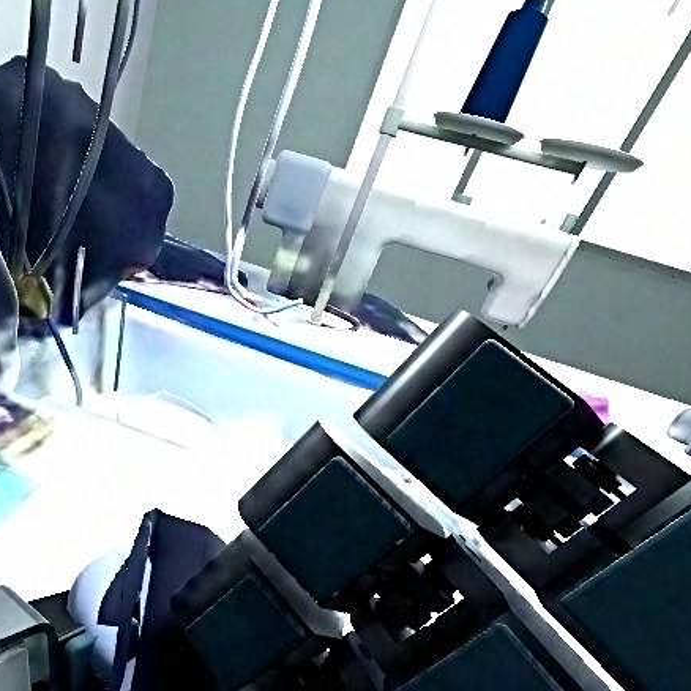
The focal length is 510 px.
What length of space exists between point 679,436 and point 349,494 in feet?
3.277

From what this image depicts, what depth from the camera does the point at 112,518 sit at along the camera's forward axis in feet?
0.832

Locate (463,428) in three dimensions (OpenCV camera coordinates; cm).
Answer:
(1.6, 1.5, 8.7)

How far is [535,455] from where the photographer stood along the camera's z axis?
8.9cm

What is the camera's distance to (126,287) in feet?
2.303

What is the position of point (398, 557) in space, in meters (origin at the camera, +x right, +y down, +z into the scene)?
(0.008, 0.040, 0.093)

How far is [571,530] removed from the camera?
0.303ft

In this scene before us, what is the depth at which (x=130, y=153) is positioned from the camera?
0.642 meters

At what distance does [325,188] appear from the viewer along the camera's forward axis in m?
0.951

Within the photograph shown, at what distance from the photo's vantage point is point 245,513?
9.5 centimetres

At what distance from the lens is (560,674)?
78mm

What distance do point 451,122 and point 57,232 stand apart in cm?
51.1

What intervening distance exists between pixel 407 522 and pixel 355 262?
91.1cm

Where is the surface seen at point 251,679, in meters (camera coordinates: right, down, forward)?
(-0.019, 0.069, 0.091)

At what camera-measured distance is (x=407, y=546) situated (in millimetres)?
92
